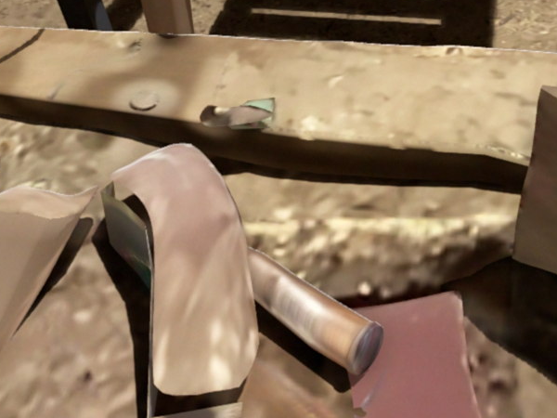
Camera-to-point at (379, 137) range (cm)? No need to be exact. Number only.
48
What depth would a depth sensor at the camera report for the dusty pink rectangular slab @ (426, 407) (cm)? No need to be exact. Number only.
40
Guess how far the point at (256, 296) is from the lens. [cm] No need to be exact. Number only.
44
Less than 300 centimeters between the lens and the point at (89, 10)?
Yes
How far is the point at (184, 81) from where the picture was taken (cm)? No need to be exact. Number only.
53
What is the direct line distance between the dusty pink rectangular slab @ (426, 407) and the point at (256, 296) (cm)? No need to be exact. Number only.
11
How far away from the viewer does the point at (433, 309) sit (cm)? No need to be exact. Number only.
43
